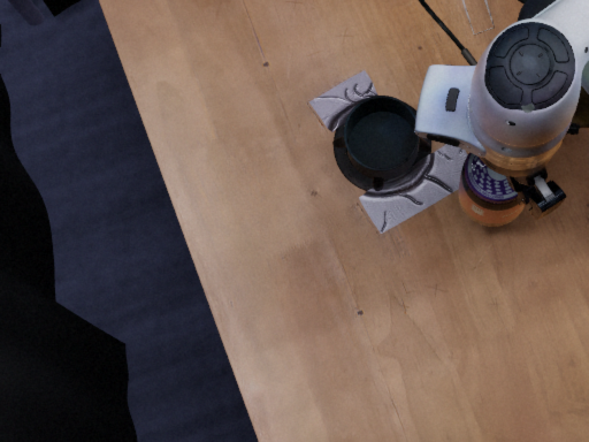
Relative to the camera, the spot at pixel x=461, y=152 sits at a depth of 173 cm.
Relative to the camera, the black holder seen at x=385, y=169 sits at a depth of 167 cm.
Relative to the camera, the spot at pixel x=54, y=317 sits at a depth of 205 cm.
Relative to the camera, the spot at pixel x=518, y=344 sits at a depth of 170 cm.
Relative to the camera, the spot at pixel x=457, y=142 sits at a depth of 138 cm.
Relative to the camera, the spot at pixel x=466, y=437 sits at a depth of 168 cm.
